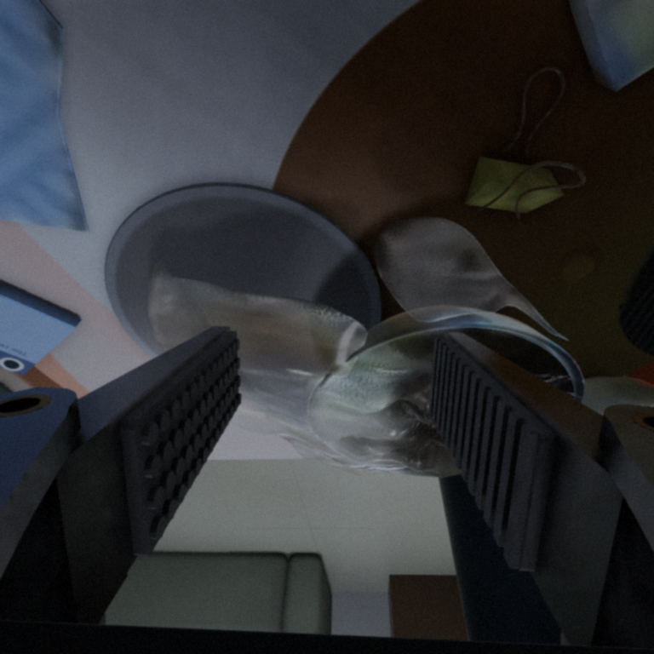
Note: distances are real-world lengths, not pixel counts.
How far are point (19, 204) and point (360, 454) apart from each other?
0.891 feet

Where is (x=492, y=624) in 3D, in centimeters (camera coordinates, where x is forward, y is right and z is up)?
(34.4, 14.7, -26.4)

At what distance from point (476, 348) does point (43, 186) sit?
0.816 feet

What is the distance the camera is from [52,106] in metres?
0.190

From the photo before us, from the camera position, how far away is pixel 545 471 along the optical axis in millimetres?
52

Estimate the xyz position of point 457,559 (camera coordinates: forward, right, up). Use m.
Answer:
(0.412, 0.139, -0.247)

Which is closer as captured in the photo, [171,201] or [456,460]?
[456,460]

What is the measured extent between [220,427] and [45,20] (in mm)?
200

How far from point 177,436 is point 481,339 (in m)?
0.183

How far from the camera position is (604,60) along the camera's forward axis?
0.519 feet

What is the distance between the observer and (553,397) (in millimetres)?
61

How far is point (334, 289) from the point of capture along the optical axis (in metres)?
0.258

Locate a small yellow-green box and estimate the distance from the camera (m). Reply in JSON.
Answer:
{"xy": [487, 185], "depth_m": 0.192}

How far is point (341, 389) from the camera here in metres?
0.236

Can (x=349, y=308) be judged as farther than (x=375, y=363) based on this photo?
Yes

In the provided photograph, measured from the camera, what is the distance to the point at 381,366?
0.725 feet

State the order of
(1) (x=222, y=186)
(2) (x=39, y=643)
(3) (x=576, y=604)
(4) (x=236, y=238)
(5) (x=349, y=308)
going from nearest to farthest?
(2) (x=39, y=643) < (3) (x=576, y=604) < (1) (x=222, y=186) < (4) (x=236, y=238) < (5) (x=349, y=308)

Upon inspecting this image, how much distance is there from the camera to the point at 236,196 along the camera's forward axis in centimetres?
21.6
